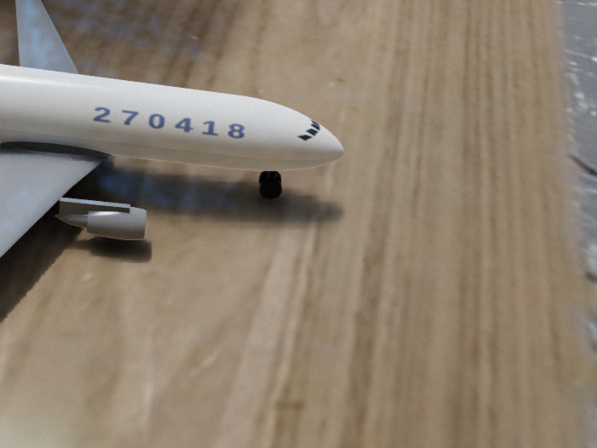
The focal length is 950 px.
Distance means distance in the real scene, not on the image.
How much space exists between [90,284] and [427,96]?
124 millimetres

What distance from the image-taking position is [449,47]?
30.4 cm

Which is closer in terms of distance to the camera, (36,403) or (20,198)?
(36,403)

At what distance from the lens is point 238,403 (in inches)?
7.28

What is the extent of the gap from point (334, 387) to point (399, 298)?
0.105 ft

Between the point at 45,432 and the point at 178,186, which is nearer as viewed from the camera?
the point at 45,432

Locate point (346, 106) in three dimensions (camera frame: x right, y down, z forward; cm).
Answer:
(1.4, -3.3, 26.8)

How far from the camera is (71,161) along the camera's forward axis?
0.689 ft

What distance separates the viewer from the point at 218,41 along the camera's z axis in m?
0.280

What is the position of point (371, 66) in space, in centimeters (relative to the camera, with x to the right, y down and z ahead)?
(2.2, -4.8, 28.6)

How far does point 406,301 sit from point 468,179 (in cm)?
5.4

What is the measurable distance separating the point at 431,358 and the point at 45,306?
0.081 metres

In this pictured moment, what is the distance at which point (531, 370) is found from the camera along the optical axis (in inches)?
8.09

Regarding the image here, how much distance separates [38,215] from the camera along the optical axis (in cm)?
19.6

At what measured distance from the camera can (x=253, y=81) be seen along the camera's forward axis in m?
0.268

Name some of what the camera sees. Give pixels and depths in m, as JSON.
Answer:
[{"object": "toy plane", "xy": [48, 123], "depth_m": 0.206}]

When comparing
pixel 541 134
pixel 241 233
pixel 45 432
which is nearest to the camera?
pixel 45 432

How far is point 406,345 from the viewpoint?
0.204 m
